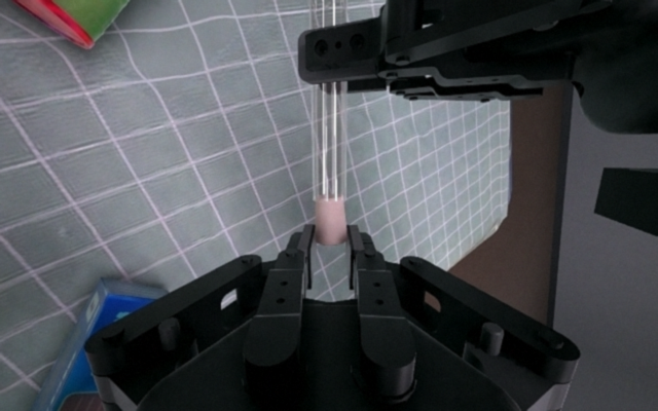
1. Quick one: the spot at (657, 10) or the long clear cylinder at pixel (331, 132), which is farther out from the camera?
the long clear cylinder at pixel (331, 132)
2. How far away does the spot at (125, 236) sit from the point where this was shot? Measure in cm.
approx. 23.4 centimetres
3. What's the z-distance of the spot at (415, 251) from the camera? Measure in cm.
approx. 48.8 centimetres
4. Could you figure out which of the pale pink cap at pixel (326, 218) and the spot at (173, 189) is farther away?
the spot at (173, 189)
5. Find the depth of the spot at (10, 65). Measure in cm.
approx. 18.0 centimetres
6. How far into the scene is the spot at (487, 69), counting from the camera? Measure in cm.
approx. 9.4 centimetres
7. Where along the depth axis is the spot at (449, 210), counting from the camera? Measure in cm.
approx. 53.0 centimetres
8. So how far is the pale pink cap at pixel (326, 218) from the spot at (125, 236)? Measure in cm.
approx. 20.6 centimetres
